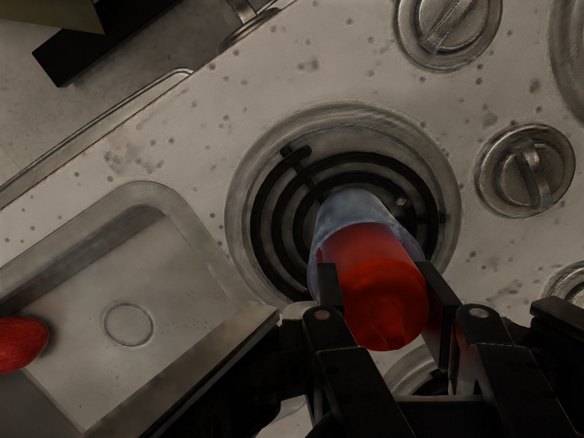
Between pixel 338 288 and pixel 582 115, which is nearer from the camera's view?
pixel 338 288

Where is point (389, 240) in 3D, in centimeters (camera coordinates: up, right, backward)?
(-0.8, 3.6, -16.5)

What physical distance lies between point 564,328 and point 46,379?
0.399 metres

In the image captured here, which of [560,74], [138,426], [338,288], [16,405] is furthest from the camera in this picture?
[16,405]

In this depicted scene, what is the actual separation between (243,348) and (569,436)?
0.065m

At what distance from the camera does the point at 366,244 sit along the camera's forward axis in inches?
6.26

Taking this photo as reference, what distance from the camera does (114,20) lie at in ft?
2.264

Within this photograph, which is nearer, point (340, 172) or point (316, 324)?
point (316, 324)

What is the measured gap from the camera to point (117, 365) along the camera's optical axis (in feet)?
1.217

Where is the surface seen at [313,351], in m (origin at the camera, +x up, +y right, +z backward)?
(-0.032, 0.005, -0.106)

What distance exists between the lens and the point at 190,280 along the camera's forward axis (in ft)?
1.133

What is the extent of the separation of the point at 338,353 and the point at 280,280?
0.156 m

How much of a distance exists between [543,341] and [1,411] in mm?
388

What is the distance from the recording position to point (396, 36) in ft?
0.737

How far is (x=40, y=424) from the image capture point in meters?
0.364

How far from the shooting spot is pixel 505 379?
3.44 inches

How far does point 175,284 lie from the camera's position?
1.137ft
